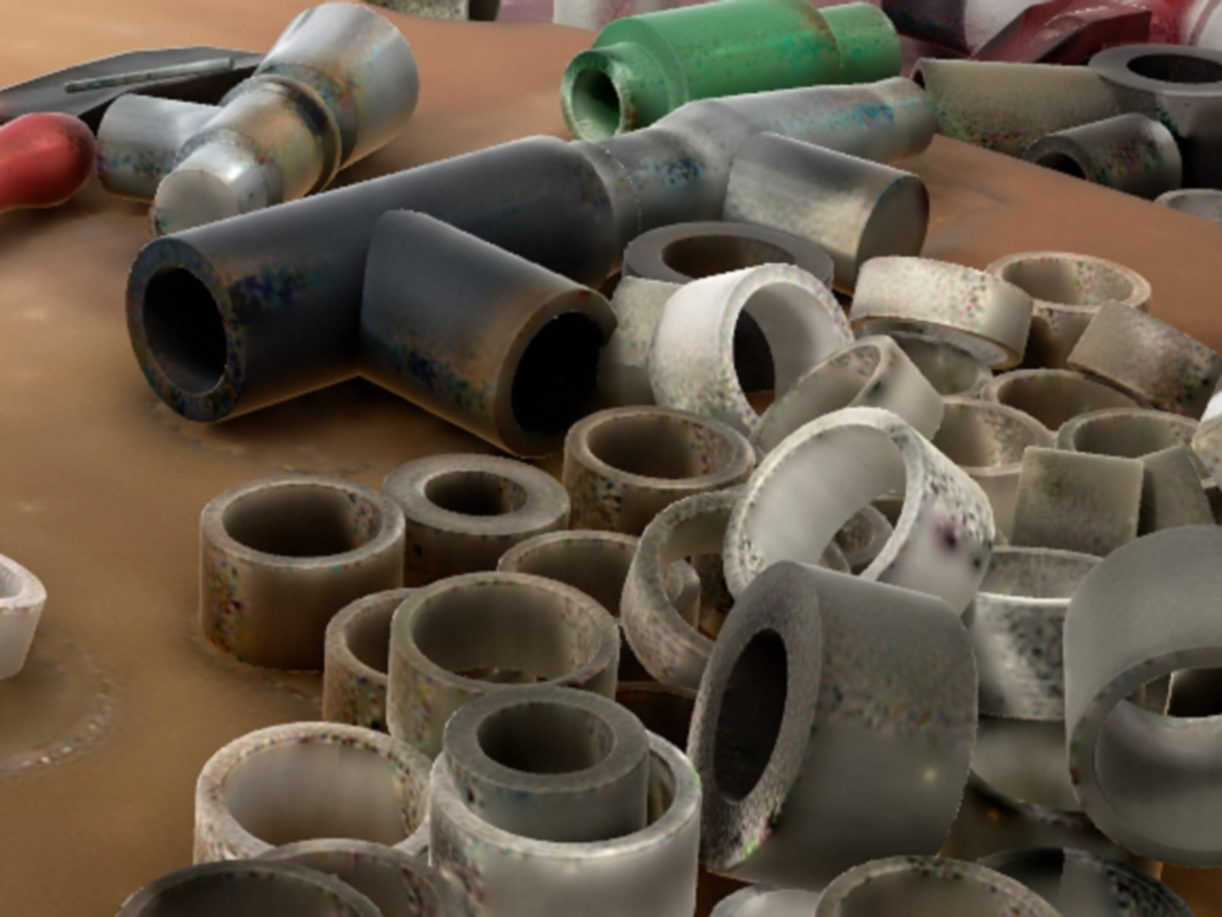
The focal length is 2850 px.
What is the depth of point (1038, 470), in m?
0.338
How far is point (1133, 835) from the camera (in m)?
0.283
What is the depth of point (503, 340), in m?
0.378
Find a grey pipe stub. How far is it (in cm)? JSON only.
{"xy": [1203, 612], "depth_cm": 27.6}
